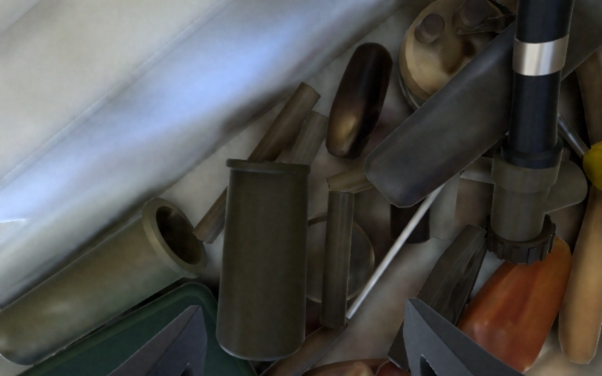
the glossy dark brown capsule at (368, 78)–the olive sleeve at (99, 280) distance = 18.3cm
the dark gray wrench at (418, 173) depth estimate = 18.8cm
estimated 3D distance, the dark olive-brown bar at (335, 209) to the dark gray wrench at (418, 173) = 4.9cm
